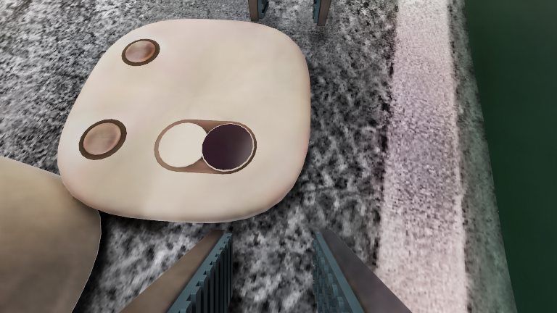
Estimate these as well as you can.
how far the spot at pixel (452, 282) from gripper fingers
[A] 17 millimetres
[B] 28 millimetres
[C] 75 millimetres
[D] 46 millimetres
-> C
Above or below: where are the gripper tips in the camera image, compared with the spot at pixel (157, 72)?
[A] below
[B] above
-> A
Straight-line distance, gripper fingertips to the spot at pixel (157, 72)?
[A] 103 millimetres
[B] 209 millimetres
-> A
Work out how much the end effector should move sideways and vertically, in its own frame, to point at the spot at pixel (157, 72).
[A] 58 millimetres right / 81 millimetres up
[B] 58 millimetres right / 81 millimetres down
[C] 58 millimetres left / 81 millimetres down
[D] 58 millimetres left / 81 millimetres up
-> D
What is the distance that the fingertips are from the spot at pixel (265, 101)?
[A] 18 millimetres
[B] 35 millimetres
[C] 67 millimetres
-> C
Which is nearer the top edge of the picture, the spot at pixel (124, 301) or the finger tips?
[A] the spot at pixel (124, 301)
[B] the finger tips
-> B
